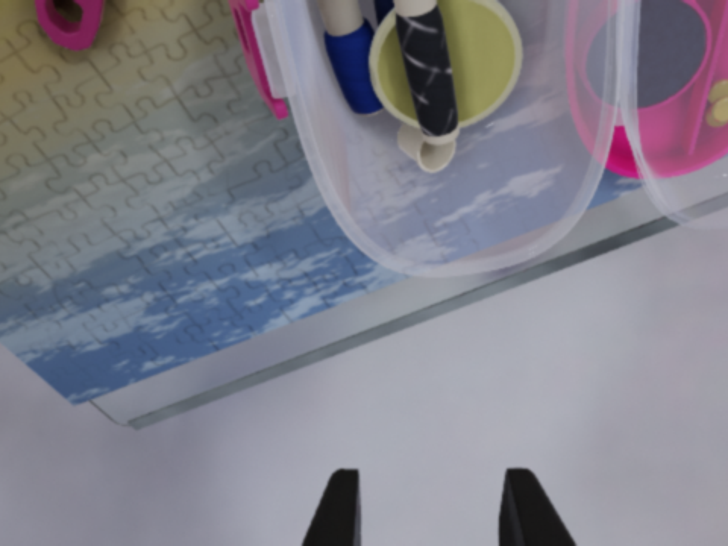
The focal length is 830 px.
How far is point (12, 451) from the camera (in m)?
0.422
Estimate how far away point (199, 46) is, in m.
0.264
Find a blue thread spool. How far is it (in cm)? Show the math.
Pixel: (355, 78)
Opposite edges: (329, 60), (369, 53)
Size in pixels = sqrt((369 - 329)**2 + (60 - 53)**2) = 41 px
Real size ~ 1.3 cm
Distance from the camera = focal length * real size / size in pixels = 830 * 1.3 / 41 = 26.3 cm
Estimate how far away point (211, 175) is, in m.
0.296
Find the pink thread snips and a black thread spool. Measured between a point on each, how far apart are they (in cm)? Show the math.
Pink thread snips: pixel (82, 35), depth ~ 24.8 cm
Black thread spool: pixel (423, 78), depth ~ 24.1 cm
Gap in the image plane ~ 10.3 cm
Depth gap = 24.8 - 24.1 = 0.7 cm
Distance = sqrt(gap in the image plane**2 + depth gap**2) = sqrt(10.3**2 + 0.7**2) = 10.3 cm
